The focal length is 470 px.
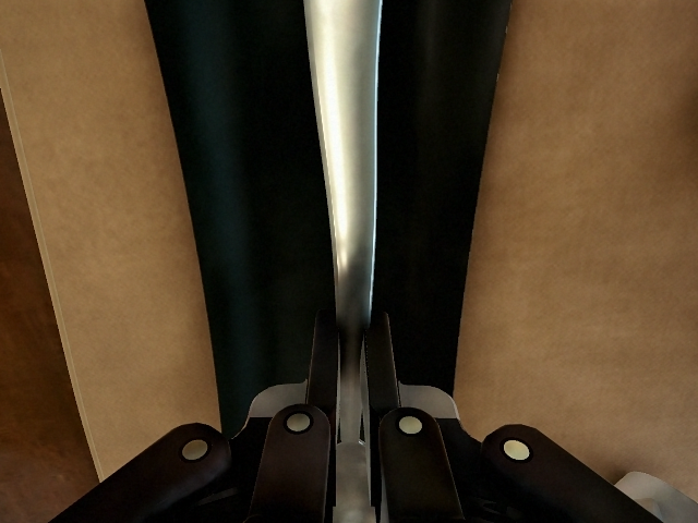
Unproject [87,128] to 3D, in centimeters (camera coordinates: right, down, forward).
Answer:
(-9.5, -4.9, 17.1)

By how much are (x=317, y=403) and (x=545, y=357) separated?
0.16 metres

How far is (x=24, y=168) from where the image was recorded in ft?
0.58

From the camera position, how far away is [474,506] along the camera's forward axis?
8.5 centimetres

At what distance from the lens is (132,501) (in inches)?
2.98

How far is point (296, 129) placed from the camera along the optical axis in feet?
0.54

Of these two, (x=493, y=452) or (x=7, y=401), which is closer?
(x=493, y=452)

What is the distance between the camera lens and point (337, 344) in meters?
0.12

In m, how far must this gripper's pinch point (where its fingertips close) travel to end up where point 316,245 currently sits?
0.06

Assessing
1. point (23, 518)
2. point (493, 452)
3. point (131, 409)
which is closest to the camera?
point (493, 452)

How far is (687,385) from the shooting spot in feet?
0.77

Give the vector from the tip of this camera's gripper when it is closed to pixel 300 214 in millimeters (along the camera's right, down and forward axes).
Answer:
(-20, -41, 47)

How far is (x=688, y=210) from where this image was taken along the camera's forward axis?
191 mm

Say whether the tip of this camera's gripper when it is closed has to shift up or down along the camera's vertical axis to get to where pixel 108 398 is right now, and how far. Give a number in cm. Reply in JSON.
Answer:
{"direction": "down", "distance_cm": 4.5}

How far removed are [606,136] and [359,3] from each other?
0.411ft

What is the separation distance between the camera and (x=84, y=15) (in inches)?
6.07

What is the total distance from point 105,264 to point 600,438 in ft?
0.86

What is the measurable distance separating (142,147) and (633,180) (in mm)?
188

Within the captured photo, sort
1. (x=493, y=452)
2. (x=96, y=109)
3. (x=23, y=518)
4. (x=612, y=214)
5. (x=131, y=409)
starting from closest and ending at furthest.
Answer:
(x=493, y=452) → (x=96, y=109) → (x=612, y=214) → (x=131, y=409) → (x=23, y=518)

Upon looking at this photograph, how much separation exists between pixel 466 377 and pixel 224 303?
0.12 metres

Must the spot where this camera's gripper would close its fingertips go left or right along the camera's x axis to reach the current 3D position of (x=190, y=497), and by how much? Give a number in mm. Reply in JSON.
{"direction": "left", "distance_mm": 28}

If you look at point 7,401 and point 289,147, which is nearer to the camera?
point 289,147

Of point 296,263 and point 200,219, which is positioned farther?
point 296,263

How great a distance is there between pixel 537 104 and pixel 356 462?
142 mm

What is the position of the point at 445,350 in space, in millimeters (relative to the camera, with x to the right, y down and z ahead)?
(41, 38, 199)

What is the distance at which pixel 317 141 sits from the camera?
168 mm

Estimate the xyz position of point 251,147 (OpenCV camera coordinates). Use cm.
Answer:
(-3.4, -4.0, 16.7)
